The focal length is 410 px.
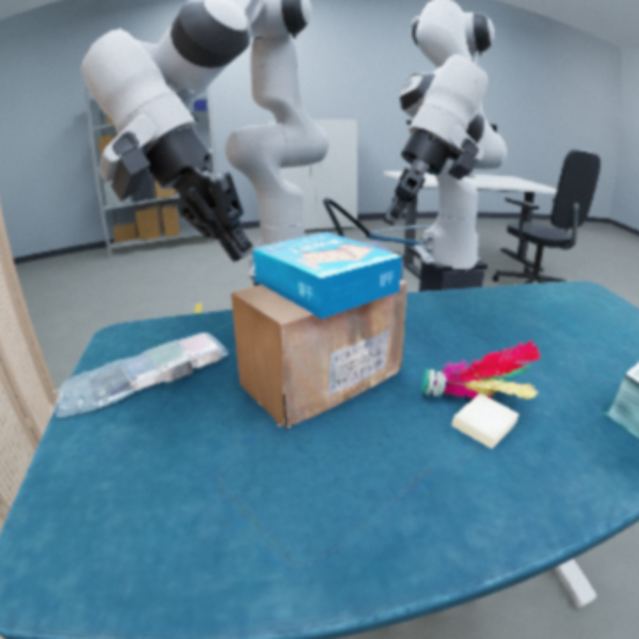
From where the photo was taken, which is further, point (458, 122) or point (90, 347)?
point (90, 347)

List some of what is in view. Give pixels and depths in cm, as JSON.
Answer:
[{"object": "cardboard box", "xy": [287, 331], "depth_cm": 48.8}, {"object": "feather shuttlecock", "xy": [465, 384], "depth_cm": 58.3}, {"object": "blue cookie box", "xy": [293, 271], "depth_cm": 51.5}]

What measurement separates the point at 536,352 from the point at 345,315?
28.4 centimetres

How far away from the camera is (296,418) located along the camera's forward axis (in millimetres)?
549

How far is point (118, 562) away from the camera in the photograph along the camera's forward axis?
0.340 m

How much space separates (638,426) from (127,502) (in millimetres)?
728

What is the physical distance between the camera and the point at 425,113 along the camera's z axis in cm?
59.9

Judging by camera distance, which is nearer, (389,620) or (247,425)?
(389,620)

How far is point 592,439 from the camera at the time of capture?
0.494m

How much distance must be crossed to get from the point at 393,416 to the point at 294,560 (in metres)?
0.264

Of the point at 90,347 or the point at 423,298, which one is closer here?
the point at 90,347

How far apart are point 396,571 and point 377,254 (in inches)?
15.45

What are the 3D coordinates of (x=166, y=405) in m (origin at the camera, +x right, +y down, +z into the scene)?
(-0.235, 0.132, 0.586)

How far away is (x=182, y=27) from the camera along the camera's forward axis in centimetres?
37.1

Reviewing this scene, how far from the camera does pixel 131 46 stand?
1.253 ft

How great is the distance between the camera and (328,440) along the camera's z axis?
0.524 metres

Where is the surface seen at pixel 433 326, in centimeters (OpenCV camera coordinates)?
(23.3, 1.3, 80.9)

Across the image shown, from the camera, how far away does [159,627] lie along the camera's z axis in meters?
0.281
